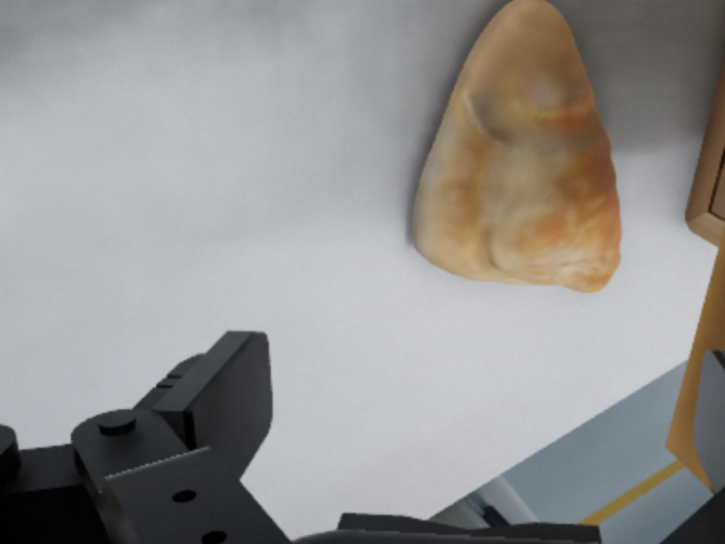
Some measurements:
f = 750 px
Is point (438, 208) leftward or rightward of the gripper? Left
What's the distance between the gripper's fingertips and the golden-brown pastry @ (486, 188)? 17.1 cm
How far is point (438, 208) in front of your fingers, counting only the direction they point? 16.8 cm
